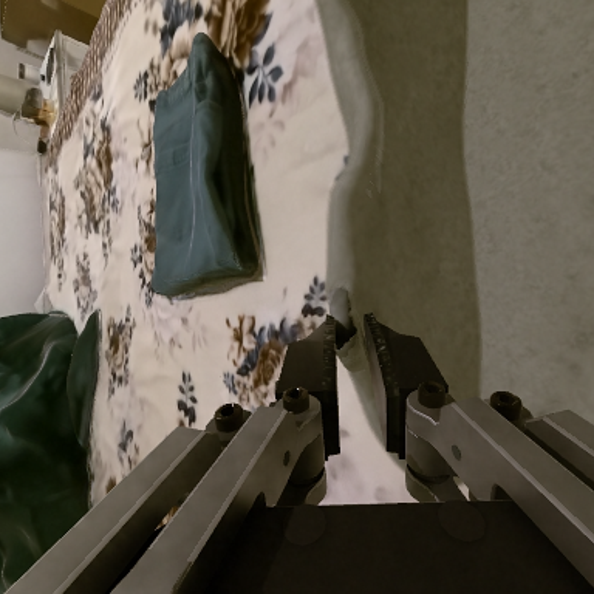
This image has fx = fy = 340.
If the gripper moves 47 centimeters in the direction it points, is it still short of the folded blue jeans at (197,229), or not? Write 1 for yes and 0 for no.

0

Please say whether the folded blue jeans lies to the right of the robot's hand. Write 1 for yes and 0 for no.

0

